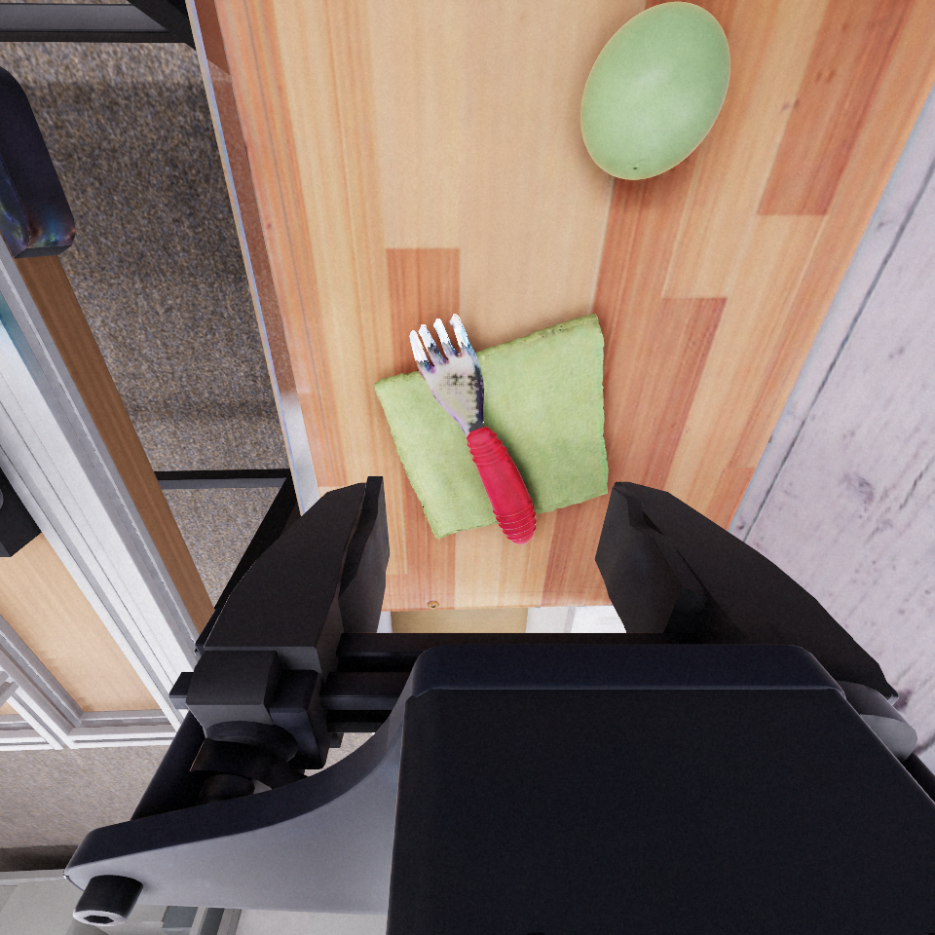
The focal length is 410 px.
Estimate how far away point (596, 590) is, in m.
0.275
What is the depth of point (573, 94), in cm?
14.2
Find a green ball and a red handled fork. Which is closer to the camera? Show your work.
Green ball: pixel (678, 82), depth ~ 11.1 cm
Red handled fork: pixel (514, 500), depth ~ 21.0 cm
Compare the depths: 11.1 < 21.0
Closer to the camera: green ball
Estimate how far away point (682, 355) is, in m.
0.192
